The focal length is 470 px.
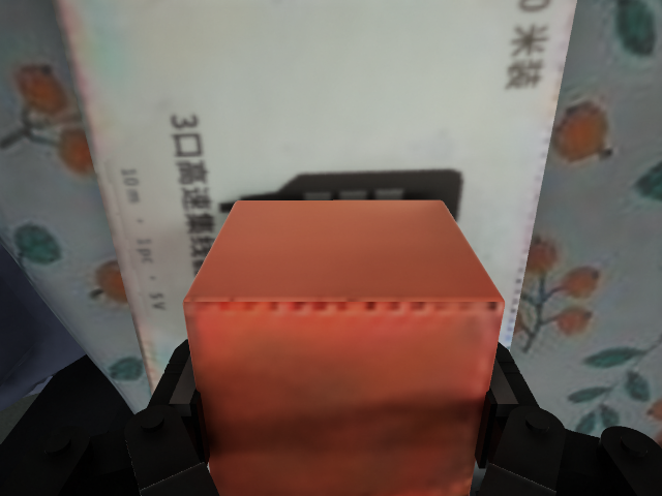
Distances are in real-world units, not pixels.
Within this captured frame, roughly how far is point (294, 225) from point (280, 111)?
0.152 ft

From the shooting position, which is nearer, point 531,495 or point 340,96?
point 531,495

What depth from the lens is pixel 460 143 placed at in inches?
6.63

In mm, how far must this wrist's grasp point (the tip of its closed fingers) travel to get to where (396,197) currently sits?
61

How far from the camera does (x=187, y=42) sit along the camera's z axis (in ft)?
0.504

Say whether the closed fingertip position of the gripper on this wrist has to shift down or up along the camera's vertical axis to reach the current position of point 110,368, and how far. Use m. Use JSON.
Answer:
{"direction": "down", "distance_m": 0.040}

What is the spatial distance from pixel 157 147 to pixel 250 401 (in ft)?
0.329

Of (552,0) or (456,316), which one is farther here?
(552,0)

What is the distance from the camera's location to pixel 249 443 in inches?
4.88

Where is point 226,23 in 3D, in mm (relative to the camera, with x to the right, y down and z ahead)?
(-34, -72, 151)

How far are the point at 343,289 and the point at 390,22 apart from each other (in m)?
0.094

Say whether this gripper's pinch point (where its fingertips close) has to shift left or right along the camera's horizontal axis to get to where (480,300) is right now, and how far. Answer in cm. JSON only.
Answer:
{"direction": "right", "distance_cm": 3.0}

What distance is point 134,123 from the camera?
166 mm

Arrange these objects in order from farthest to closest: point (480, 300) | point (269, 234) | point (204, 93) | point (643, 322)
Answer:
1. point (643, 322)
2. point (204, 93)
3. point (269, 234)
4. point (480, 300)

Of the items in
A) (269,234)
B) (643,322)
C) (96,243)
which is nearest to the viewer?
(269,234)

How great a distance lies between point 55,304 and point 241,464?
0.184 metres

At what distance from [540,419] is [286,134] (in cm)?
11.8

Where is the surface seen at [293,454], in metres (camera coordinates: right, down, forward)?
(-0.010, 0.055, 0.126)

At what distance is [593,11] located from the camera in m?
0.191

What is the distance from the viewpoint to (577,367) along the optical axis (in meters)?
0.275

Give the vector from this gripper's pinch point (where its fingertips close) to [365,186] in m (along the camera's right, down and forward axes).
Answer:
(0.010, -0.054, 0.024)

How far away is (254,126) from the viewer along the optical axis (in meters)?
0.166

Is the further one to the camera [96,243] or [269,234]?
[96,243]

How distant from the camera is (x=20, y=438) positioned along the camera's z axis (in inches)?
19.13

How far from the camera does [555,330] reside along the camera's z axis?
0.864 ft

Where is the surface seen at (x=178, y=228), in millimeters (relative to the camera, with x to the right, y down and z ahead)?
(-60, -7, 184)

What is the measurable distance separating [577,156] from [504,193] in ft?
0.224
